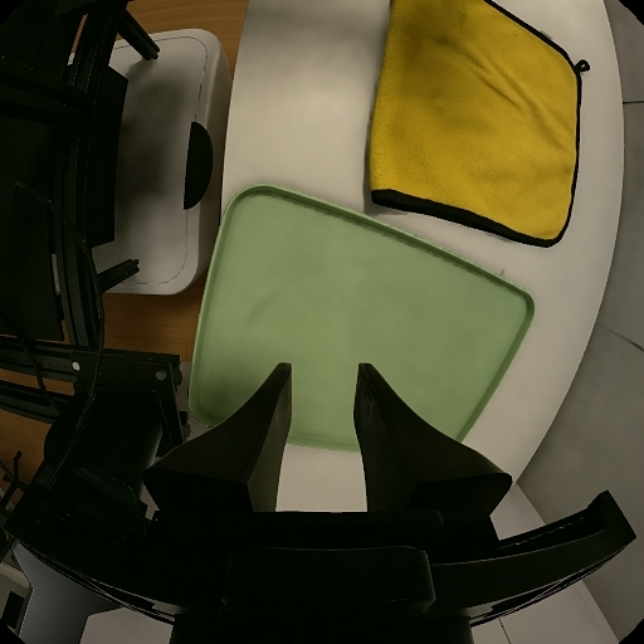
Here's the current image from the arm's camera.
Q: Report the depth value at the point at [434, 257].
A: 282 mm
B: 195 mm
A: A
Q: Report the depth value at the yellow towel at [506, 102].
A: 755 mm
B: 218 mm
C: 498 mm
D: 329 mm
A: B
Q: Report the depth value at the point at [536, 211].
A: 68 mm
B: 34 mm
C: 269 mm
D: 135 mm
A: C
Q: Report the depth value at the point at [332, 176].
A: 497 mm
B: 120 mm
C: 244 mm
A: C
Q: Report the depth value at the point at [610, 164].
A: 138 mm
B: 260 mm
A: B
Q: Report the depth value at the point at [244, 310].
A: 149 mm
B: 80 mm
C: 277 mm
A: C
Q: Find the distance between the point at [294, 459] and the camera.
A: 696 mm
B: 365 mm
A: B
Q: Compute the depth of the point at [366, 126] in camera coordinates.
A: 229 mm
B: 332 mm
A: A
